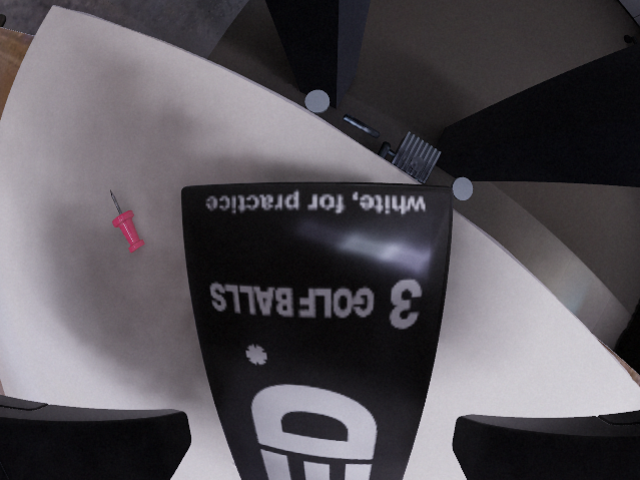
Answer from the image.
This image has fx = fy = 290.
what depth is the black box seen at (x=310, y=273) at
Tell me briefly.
Approximately 0.039 m.
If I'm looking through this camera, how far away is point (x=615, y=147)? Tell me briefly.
Maybe 0.209 m.
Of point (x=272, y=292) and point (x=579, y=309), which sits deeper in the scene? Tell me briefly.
Point (x=579, y=309) is deeper.
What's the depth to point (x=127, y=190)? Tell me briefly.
Its depth is about 0.082 m.
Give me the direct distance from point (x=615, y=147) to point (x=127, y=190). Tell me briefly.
~0.471 m
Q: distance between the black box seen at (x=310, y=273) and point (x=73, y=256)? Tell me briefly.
Straight line: 0.112 m.
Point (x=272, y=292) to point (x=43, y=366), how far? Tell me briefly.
About 0.191 m apart.
